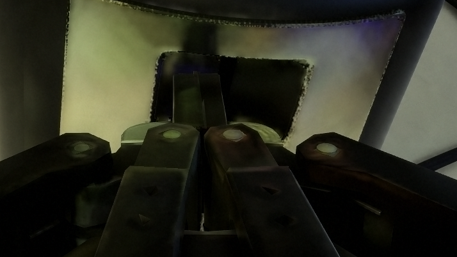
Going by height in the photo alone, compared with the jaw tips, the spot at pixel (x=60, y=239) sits lower.
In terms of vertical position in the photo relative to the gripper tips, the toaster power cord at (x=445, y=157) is further down.
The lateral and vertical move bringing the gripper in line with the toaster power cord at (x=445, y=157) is 14.9 centimetres to the right and 10.7 centimetres down.
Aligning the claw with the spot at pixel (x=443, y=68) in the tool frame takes 17.5 centimetres to the right and 8.3 centimetres down.
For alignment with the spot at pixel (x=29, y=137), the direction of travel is left.
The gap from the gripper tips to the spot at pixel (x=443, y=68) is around 32.3 centimetres.
